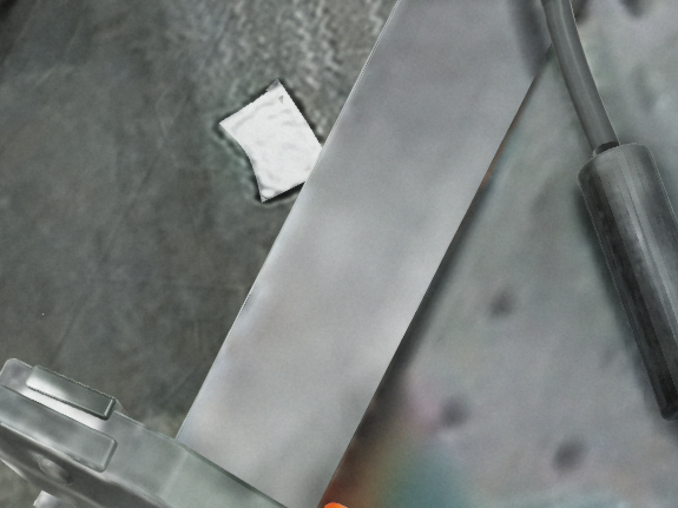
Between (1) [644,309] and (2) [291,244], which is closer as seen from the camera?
(1) [644,309]

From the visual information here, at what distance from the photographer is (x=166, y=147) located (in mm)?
1266

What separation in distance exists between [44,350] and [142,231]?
0.093 meters

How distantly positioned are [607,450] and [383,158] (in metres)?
0.086

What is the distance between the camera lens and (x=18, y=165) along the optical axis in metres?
1.270

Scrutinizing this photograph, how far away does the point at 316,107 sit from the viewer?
126.7 cm

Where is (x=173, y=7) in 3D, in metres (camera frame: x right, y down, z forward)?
(-0.104, -0.155, 1.299)

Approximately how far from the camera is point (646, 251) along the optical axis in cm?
41.8

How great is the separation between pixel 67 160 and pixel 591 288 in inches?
34.24

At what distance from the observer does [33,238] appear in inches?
49.33

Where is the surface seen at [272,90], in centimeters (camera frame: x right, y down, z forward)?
(-4.1, -10.1, 127.3)

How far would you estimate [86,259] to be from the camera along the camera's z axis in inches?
49.03

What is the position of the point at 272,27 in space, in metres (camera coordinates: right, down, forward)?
(-0.041, -0.142, 1.288)

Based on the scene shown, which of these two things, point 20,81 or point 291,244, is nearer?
point 291,244

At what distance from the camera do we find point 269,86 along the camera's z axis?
1.275 metres

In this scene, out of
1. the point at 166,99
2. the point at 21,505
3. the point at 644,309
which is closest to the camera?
the point at 644,309

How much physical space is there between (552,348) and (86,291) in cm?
83.6

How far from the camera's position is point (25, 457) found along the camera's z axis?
410 mm

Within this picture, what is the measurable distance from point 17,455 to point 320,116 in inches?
34.01

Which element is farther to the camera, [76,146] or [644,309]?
[76,146]

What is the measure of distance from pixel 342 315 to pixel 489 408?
0.043 meters

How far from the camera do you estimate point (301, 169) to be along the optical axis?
1254 millimetres

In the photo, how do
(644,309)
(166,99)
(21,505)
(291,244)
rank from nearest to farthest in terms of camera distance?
1. (644,309)
2. (291,244)
3. (21,505)
4. (166,99)
